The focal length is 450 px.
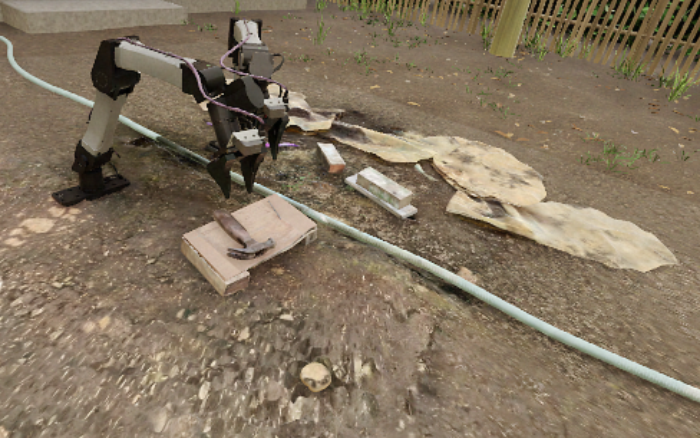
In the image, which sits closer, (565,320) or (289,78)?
(565,320)

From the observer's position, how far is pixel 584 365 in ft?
3.325

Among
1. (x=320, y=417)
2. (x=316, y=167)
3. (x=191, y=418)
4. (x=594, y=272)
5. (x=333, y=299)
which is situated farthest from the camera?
(x=316, y=167)

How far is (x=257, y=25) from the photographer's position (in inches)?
49.85

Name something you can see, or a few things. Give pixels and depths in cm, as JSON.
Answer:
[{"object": "long pale wooden board", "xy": [403, 214], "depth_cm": 142.7}, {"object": "pale wooden block", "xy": [370, 183], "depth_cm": 148.1}, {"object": "flat stained beige sheet", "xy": [626, 250], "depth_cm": 148.5}]

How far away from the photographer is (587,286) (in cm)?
129.8

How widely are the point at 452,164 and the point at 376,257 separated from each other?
84.8 centimetres

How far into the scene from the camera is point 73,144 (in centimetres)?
141.5

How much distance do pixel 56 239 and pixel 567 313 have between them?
1.267m

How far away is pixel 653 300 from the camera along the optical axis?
1.288 meters

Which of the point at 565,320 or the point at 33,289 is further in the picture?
the point at 565,320

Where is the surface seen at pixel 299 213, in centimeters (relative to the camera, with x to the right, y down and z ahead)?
(-13.6, -1.6, 116.7)

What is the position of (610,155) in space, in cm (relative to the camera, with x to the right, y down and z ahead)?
(122.0, -30.2, 225.2)

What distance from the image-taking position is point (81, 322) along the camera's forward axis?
0.845 meters

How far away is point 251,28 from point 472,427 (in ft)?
3.576

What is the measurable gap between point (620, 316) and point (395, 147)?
1008 millimetres

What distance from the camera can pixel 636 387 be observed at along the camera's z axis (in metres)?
0.989

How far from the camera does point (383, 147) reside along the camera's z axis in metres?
1.886
